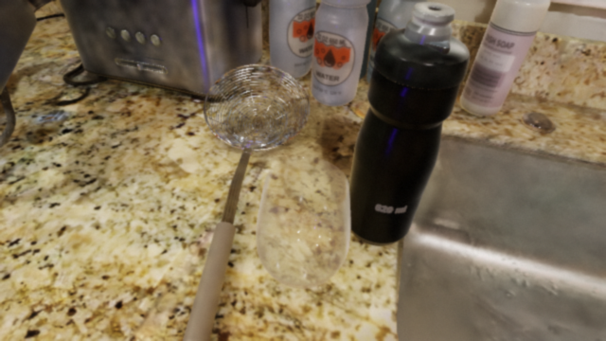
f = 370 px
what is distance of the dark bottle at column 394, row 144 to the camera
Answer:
Somewhere near 28.8 cm.
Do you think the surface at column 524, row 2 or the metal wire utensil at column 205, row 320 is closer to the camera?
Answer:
The metal wire utensil at column 205, row 320 is nearer.
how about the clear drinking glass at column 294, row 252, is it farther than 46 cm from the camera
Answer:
No
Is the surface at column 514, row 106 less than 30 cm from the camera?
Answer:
No
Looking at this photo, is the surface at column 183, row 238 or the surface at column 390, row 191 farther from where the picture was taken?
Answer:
The surface at column 183, row 238 is further away.
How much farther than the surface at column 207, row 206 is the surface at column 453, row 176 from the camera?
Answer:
Looks like 19.9 cm.
